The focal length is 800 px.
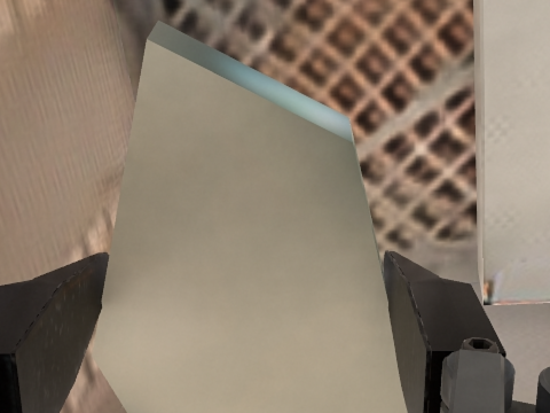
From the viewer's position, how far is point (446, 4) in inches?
9.79

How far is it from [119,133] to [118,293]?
109mm

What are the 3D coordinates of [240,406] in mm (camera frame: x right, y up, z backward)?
(-8, -46, -184)

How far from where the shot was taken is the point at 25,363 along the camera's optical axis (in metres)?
0.124

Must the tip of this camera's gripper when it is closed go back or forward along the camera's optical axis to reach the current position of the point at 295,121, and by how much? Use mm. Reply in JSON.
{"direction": "back", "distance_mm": 30}

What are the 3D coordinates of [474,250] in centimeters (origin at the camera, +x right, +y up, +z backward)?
(7.3, -1.6, -29.1)

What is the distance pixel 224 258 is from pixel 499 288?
0.136m

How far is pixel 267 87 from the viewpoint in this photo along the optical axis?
0.506 feet

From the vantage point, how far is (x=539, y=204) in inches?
9.90

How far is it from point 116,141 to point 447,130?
0.111 metres

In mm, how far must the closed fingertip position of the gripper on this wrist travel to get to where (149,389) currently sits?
37

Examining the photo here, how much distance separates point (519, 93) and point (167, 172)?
12.5 cm

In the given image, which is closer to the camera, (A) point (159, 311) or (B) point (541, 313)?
(A) point (159, 311)

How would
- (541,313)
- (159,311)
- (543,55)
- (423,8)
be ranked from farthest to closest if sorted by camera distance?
(541,313) > (423,8) > (543,55) > (159,311)

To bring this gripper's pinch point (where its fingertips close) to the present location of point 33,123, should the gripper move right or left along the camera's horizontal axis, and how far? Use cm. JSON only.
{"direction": "left", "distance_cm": 5.8}

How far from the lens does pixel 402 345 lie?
146 mm

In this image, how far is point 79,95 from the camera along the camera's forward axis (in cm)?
24.0

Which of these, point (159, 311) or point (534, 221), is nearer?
point (159, 311)

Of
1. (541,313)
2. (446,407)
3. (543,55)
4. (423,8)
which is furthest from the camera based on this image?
(541,313)

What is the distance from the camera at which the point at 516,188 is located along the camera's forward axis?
0.819 feet

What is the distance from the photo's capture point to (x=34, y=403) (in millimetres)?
128

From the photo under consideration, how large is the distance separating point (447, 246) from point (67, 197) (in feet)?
0.452

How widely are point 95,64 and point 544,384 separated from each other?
18.4cm

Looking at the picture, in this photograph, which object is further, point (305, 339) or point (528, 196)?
point (528, 196)

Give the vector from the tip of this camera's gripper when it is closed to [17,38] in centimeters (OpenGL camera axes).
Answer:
(-6.0, 5.6, -2.7)

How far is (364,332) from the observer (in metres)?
0.173

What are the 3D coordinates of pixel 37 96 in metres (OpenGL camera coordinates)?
(-0.064, 0.030, -0.217)
